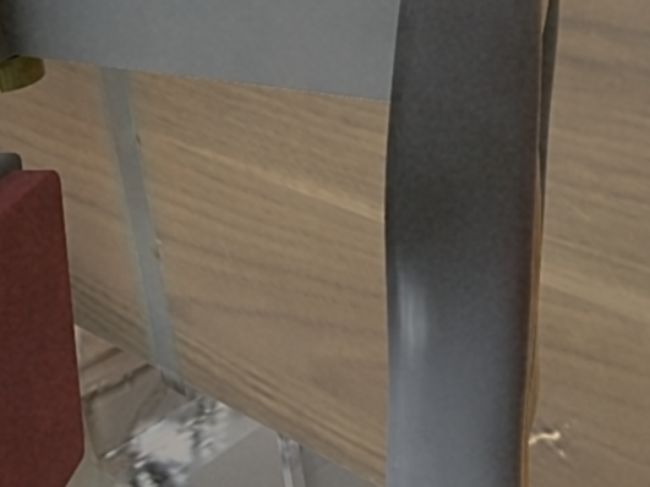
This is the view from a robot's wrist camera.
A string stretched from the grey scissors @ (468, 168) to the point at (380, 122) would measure 35.8 centimetres.
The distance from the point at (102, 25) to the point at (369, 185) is 28.7 centimetres.
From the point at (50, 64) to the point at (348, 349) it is 16.4 centimetres.
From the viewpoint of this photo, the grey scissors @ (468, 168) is 9.2 centimetres away.
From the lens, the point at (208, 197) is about 53.3 centimetres away.
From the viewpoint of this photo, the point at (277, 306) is 52.9 centimetres away.
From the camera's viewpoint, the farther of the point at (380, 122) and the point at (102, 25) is the point at (380, 122).
